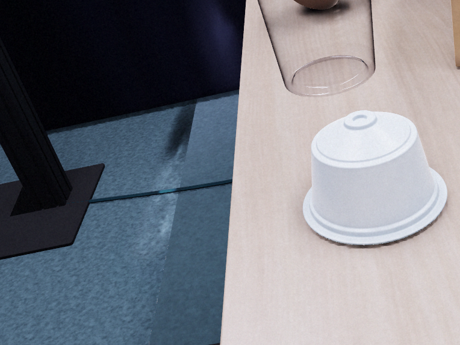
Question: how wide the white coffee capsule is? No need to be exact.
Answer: 5 cm

